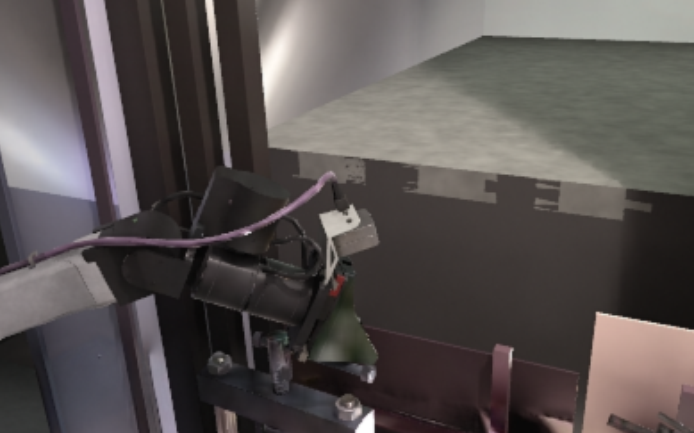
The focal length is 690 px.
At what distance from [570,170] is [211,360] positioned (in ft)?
2.032

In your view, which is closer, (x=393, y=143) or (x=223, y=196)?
(x=223, y=196)

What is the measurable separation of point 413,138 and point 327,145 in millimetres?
161

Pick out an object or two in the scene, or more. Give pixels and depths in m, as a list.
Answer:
- heat press machine [218, 385]: 0.815 m

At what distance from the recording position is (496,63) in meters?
2.028

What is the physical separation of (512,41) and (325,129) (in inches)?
52.57

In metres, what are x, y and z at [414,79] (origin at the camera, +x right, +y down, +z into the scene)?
(0.180, -0.364, 1.824)

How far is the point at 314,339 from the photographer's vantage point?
2.224ft

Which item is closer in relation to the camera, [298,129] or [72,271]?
[72,271]

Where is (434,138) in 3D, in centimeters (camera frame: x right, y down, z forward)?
(16.2, -14.5, 127.3)

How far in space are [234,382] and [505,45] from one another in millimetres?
1871

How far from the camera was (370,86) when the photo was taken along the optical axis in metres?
1.750

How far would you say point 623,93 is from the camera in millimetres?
1589

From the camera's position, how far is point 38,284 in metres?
0.612

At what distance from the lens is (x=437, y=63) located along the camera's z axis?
2.055 m

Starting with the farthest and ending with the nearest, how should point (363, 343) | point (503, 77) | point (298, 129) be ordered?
1. point (503, 77)
2. point (298, 129)
3. point (363, 343)

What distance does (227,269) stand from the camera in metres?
0.637

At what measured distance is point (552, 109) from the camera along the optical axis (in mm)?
1459
